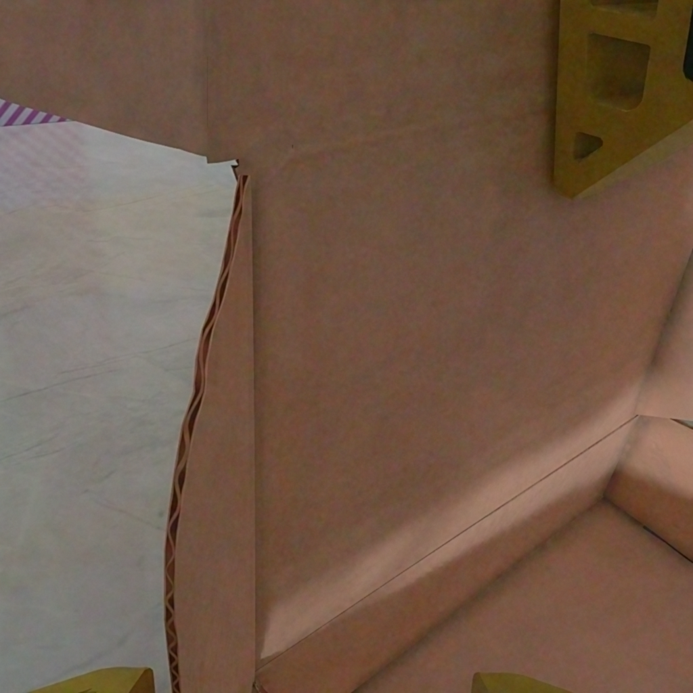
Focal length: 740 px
1. Do we move right or left to line up with the spot at pixel (591, 529)?
Right for the spot at pixel (591, 529).
2. Compute the lateral displacement of the spot at pixel (191, 181) from the center of the fingertips.
8.9 centimetres to the left.
3. Along the approach vector, what's the offset from the TCP to the spot at pixel (131, 482)?
Close to 14.2 centimetres.
4. Looking through the gripper camera, what's the vertical distance between the gripper's aim line and the spot at pixel (191, 181)?
Move 1.6 centimetres up.
5. Please estimate how far the spot at pixel (191, 181) lies ahead of the gripper tips along its pointing axis.
38.8 centimetres along the approach axis.
6. How far across, left or right, is the spot at pixel (131, 482) from the jaws?
About 6.6 centimetres to the left, I think.
